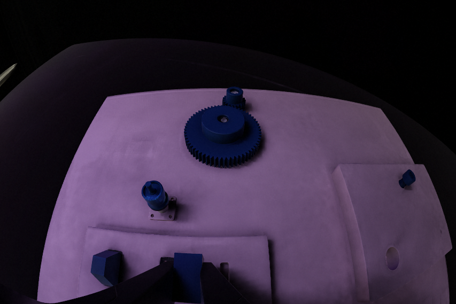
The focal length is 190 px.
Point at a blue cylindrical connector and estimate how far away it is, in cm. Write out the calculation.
Location: (154, 193)
Opposite edges: (145, 201), (164, 190)
Apparent size = sqrt((164 - 145)^2 + (201 - 190)^2) = 22 px
Physical size: about 1.2 cm
Depth = focal length * physical size / apparent size = 190 * 1.2 / 22 = 10.4 cm
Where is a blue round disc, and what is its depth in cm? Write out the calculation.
Location: (202, 130)
Opposite edges: (184, 136), (260, 136)
Apparent size = 260 - 184 = 76 px
Physical size: about 5.9 cm
Depth = focal length * physical size / apparent size = 190 * 5.9 / 76 = 14.8 cm
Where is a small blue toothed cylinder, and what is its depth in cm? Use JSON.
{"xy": [236, 99], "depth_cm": 16.2}
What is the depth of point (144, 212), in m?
0.12
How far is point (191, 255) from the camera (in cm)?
7.0
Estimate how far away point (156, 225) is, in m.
0.12
